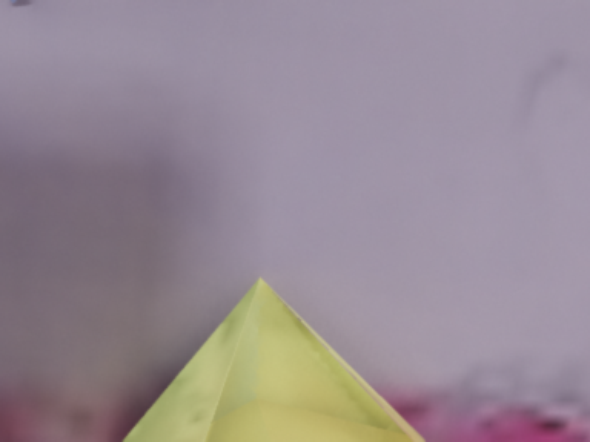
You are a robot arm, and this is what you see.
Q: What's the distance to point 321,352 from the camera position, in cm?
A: 11.9 cm
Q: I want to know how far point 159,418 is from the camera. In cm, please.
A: 11.2 cm
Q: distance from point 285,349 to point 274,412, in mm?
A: 9 mm
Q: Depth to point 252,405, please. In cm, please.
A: 11.8 cm
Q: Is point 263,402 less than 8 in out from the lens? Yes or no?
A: yes
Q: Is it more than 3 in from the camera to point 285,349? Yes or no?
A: yes
